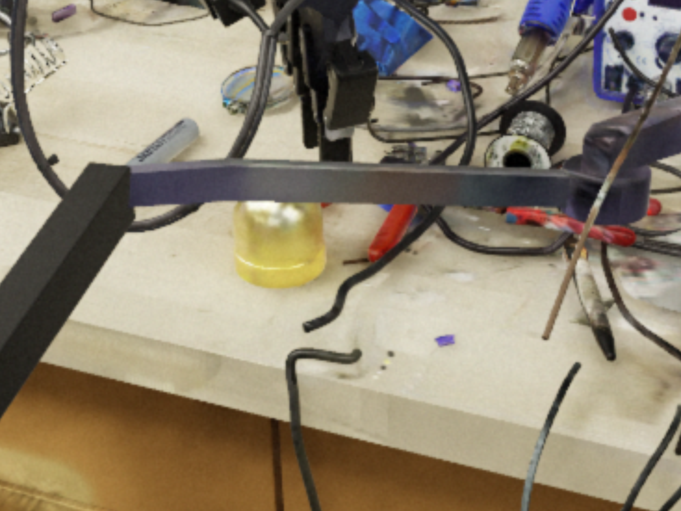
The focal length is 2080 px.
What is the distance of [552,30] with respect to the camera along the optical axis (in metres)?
1.654

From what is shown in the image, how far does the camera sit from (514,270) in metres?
1.514

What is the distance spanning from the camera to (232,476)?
5.031 feet

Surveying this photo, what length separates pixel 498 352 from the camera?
1429 millimetres

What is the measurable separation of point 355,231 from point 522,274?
13.6 cm

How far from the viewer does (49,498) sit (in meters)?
1.633

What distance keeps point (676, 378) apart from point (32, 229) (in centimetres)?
50.4

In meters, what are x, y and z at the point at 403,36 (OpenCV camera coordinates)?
(0.053, -0.186, 1.779)

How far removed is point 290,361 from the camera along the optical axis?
55.18 inches

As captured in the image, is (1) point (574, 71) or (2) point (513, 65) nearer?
(2) point (513, 65)

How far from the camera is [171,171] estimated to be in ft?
3.321

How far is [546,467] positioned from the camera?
1.370 m

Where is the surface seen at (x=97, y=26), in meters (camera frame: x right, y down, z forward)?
(-0.219, -0.206, 1.871)

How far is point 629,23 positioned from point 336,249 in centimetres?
31.5

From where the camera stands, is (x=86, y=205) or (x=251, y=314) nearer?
(x=86, y=205)

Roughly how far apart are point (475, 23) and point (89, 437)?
21.11 inches
